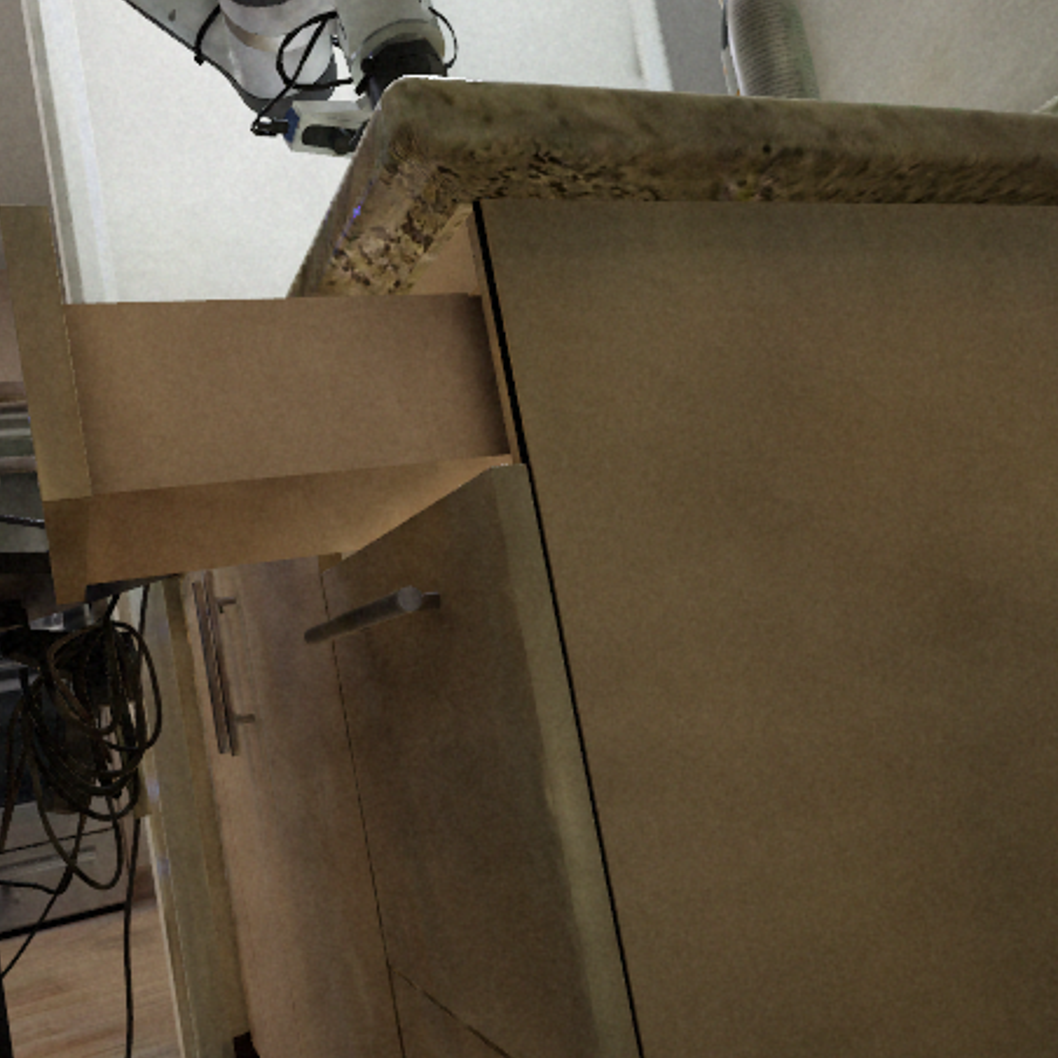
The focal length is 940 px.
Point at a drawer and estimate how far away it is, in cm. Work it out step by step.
Location: (497, 785)
Opposite edges: (409, 519), (512, 1057)
Size in the image = √((512 - 409)² + (1057 - 519)²) = 548 px
Actual size ≈ 27.9 cm
Distance from the camera = focal length · actual size / size in the image = 940 · 27.9 / 548 = 47.9 cm
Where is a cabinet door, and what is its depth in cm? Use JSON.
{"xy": [335, 991], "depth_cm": 83.1}
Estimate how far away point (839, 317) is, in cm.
48.4
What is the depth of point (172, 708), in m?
1.45
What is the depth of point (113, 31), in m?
1.58
